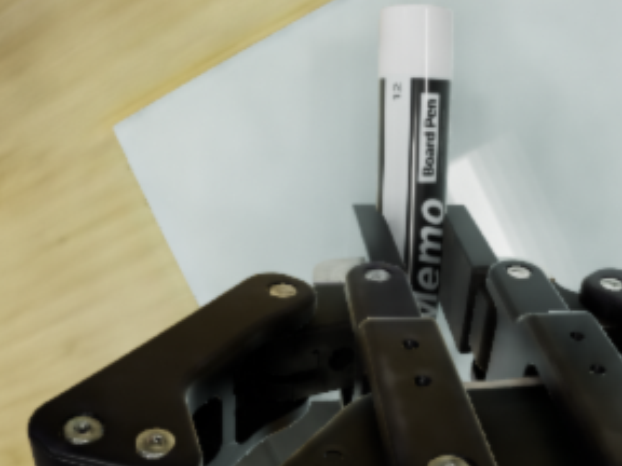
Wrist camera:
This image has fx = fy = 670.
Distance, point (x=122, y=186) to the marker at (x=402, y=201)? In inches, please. 4.1
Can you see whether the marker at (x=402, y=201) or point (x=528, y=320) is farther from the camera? marker at (x=402, y=201)
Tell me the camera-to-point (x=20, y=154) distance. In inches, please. 8.7
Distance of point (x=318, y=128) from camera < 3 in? no
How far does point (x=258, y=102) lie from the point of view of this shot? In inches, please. 7.9
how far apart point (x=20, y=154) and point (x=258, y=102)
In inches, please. 3.5
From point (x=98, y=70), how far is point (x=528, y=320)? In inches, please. 6.5
